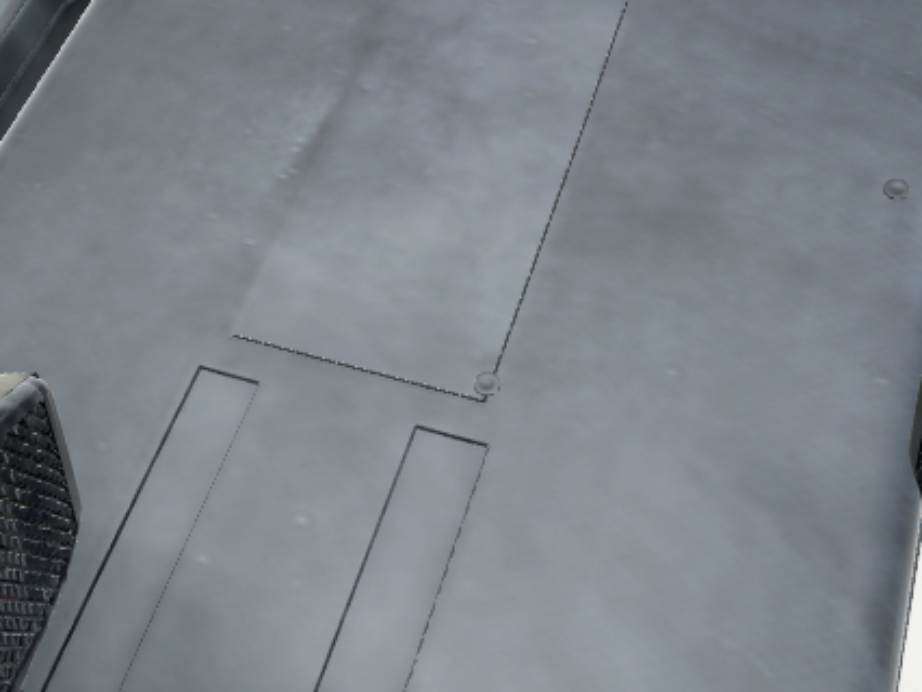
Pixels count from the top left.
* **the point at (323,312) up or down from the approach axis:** down
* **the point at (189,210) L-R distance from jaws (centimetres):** left 5.0
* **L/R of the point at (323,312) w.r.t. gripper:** left
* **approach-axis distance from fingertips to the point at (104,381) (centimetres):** 4.2
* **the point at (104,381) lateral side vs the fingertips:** left
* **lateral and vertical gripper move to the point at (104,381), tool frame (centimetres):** left 5.9 and down 2.1
